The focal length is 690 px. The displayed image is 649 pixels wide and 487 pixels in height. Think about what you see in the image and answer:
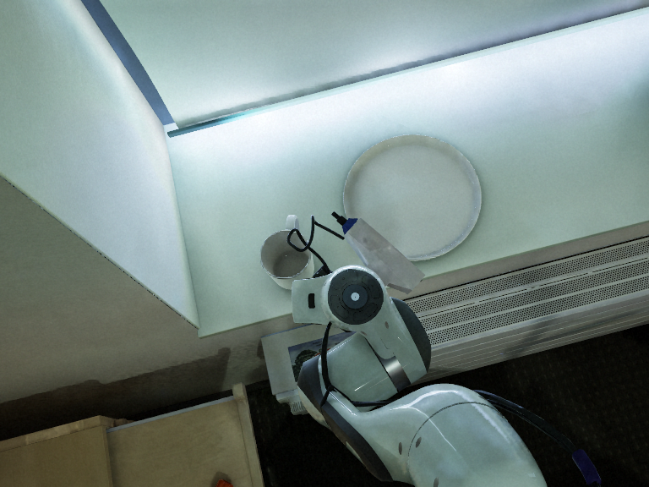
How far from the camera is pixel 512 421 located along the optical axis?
75.39 inches

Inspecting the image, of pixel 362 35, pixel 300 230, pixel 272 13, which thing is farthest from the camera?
pixel 300 230

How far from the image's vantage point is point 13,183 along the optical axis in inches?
27.05

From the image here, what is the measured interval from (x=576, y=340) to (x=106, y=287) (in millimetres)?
1258

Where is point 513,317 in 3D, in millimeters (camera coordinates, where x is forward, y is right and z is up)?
(1420, 390, -153)

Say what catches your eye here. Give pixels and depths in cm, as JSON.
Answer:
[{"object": "white plate", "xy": [410, 197], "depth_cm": 134.3}]

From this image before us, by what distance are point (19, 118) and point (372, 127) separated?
2.622 ft

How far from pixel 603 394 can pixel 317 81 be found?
3.982 ft

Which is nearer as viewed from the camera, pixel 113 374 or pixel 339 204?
pixel 339 204

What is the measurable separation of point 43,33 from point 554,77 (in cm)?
97.9

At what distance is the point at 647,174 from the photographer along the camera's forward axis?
1.315 m

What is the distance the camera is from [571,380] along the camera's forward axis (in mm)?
1932

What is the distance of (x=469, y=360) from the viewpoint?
5.438 ft

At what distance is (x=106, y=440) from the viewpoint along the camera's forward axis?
4.302ft

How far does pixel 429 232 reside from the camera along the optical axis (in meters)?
1.316

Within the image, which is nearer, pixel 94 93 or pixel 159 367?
pixel 94 93

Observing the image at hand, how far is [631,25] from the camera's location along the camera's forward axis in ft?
4.678

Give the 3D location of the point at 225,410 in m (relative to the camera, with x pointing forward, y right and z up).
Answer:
(1.331, -0.190, -0.319)
